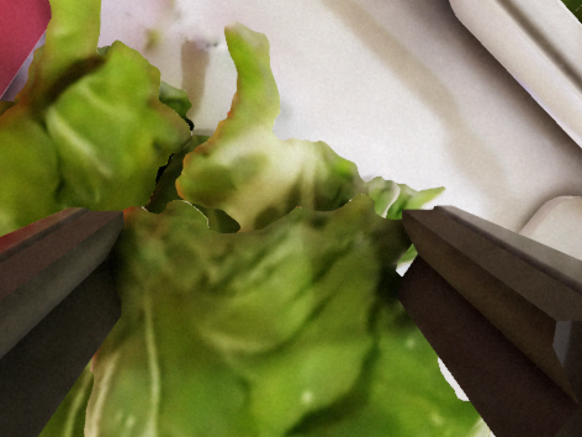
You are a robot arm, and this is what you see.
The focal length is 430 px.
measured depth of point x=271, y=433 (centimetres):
9.5
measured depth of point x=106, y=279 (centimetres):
9.2
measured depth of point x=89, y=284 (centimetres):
8.5
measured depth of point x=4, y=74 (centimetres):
17.6
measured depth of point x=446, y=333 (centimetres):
7.7
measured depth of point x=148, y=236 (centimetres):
9.3
